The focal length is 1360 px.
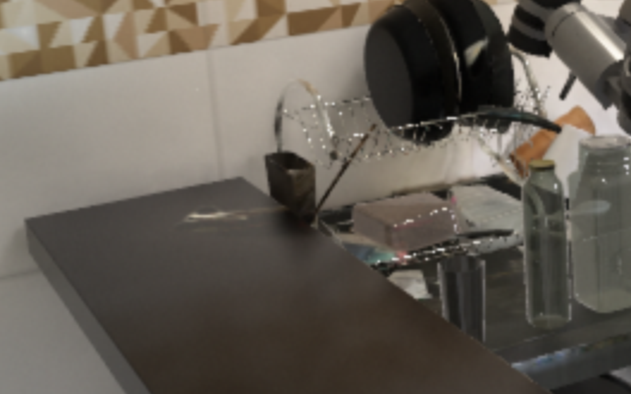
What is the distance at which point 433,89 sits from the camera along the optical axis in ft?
7.35

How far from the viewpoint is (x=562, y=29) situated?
188.2 cm

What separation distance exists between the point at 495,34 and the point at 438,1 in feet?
0.37

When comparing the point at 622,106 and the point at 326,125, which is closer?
the point at 622,106

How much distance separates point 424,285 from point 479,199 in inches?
7.65

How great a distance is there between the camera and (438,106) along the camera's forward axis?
225.1 centimetres

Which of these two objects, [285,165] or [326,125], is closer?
[326,125]

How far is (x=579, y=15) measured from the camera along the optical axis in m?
1.88

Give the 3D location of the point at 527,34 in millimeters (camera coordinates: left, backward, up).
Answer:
(-310, -1976, 239)

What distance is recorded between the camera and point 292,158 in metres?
2.30

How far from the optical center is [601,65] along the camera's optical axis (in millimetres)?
1809

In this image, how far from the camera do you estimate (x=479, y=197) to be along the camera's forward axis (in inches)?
95.79

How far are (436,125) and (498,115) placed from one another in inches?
4.18

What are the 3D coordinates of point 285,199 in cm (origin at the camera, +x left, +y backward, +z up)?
(4.9, -224.0, -0.4)

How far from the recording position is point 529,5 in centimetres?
195.3

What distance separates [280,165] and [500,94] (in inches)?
15.50
